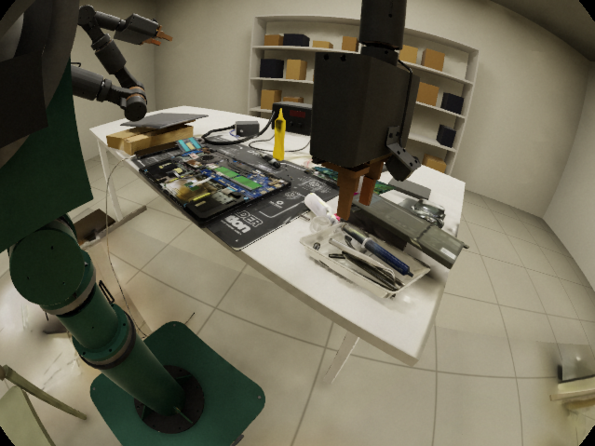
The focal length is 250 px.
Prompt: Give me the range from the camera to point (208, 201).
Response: 46.0 cm.

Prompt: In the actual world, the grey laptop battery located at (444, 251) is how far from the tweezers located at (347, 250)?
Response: 14.7 cm.

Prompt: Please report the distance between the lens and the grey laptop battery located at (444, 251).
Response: 31.6 cm.

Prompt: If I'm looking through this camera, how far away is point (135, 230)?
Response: 164.9 cm.

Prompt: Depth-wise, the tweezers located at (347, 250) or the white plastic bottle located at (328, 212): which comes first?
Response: The tweezers.

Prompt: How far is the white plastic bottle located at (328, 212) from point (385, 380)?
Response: 96.5 cm.

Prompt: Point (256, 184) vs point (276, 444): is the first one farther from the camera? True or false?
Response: False.

